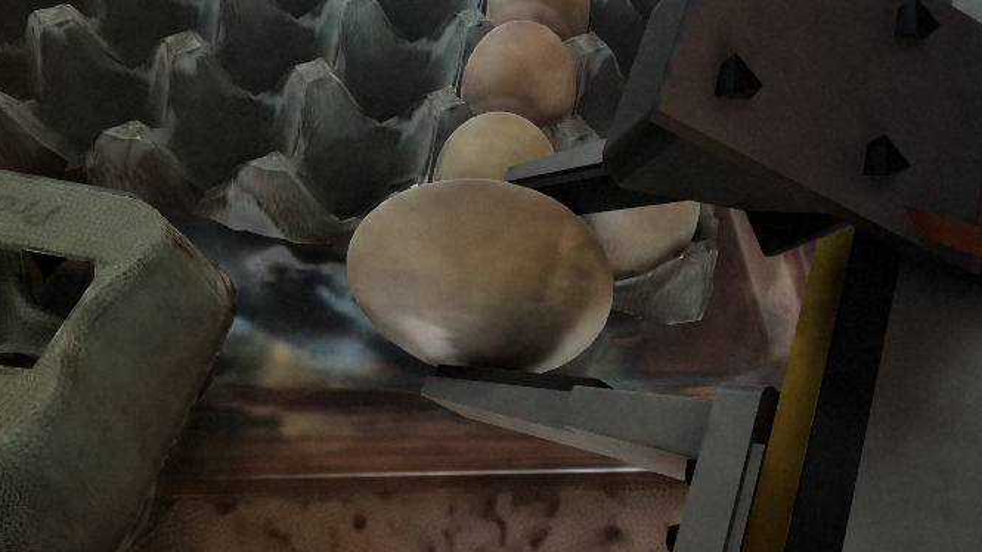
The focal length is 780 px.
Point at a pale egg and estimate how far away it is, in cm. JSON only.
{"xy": [496, 273], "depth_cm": 14.5}
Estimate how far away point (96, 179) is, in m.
0.260
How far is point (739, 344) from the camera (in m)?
0.297
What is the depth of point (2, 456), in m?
0.160
